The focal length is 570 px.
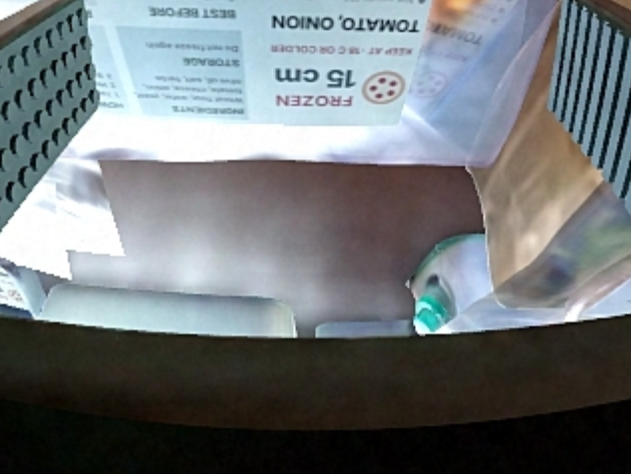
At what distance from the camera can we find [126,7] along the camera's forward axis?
148 mm

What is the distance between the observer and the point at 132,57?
16.5 centimetres

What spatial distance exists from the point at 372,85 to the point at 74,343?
165 mm

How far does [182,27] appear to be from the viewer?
0.154 m

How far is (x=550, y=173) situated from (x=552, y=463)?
0.191 meters

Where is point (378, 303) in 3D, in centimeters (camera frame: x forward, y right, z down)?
(41.0, 4.5, 4.8)

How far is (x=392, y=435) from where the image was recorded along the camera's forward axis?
2.1 centimetres

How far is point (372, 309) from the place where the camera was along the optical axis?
419mm

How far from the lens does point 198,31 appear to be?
6.13 inches

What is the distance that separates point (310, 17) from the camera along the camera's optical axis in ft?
0.497

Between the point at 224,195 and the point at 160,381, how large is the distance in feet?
0.886

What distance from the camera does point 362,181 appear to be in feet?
0.914

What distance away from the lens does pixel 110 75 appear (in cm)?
17.3

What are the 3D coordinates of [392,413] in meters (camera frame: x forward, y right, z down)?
(0.023, 0.003, 0.008)

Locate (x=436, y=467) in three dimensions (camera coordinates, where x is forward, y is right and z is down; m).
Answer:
(0.020, 0.004, 0.009)
